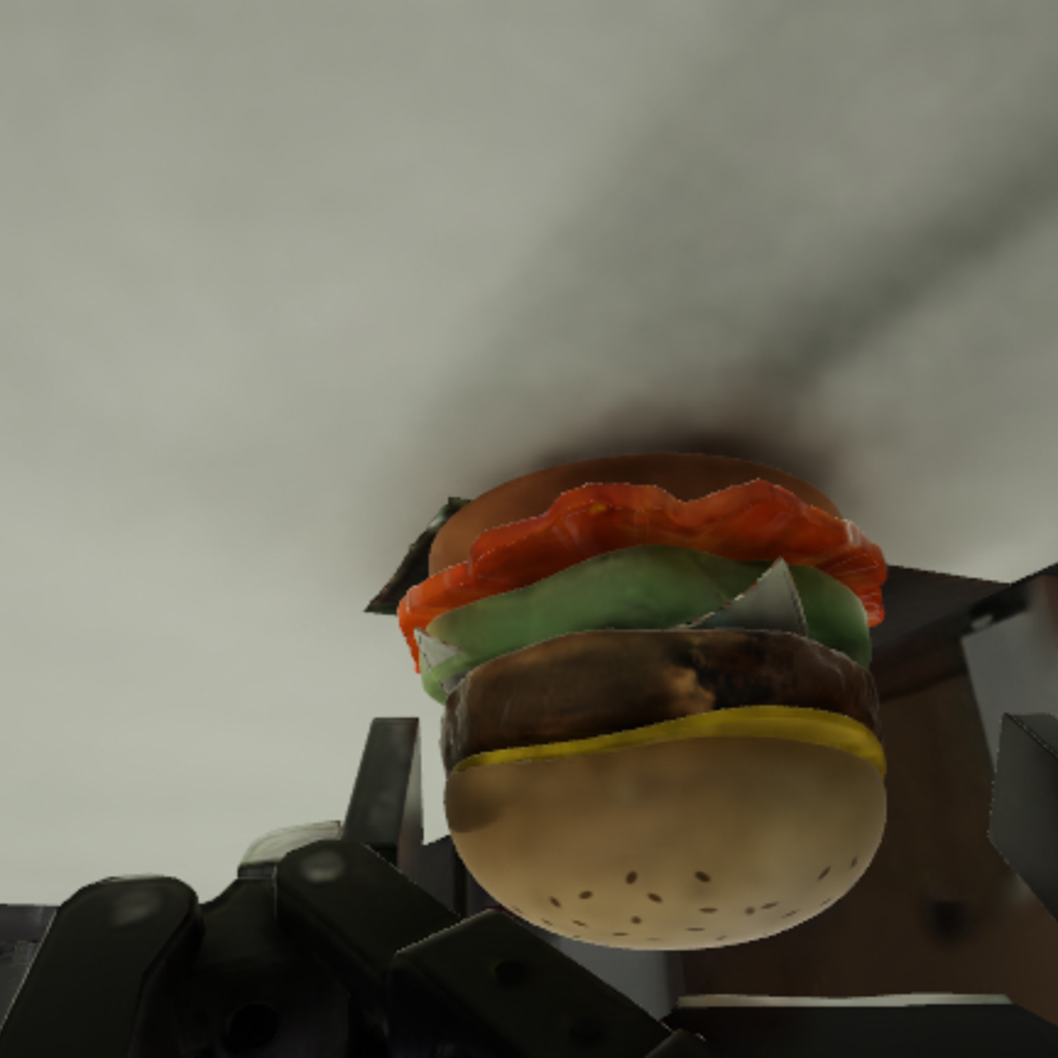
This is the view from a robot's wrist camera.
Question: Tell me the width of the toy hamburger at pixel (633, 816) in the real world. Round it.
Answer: 6 cm wide.

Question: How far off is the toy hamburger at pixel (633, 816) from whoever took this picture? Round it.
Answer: Looks like 13 cm.

